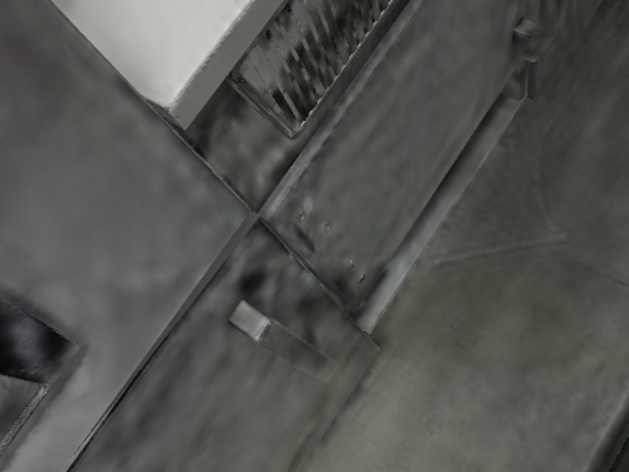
From the look of it, the cabinet door seen at (470, 58) is 39 centimeters from the camera.
The Euclidean distance from the spot at pixel (176, 306) to the cabinet door seen at (470, 58) measures 23 centimeters.
Seen from the camera, the spot at pixel (2, 456) lies at a depth of 22 centimeters.
Going straight from the spot at pixel (315, 285) to the spot at pixel (2, 456) covers 18 centimeters.
Seen from the camera, the spot at pixel (315, 285) lies further off than the spot at pixel (67, 135) by about 19 centimeters.
Measured from the camera, the spot at pixel (176, 306) is 27 centimeters away.
